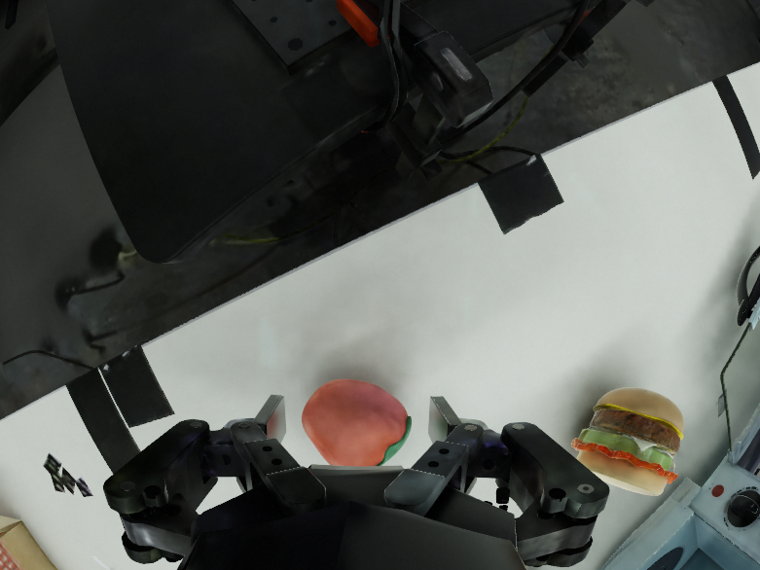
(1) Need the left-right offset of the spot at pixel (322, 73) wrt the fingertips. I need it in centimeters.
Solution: Left by 2.1 cm.
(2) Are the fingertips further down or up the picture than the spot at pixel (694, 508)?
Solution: Up.
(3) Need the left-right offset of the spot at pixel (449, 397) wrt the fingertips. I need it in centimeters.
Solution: Right by 5.5 cm.
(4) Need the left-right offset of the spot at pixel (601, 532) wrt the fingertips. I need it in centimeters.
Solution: Right by 22.2 cm.
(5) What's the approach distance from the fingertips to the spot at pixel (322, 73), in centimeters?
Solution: 0.6 cm.
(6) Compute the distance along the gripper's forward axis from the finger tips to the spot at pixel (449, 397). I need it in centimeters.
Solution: 2.4 cm.
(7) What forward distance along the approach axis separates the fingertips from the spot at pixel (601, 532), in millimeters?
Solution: 30 mm.
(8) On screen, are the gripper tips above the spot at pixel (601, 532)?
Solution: Yes.
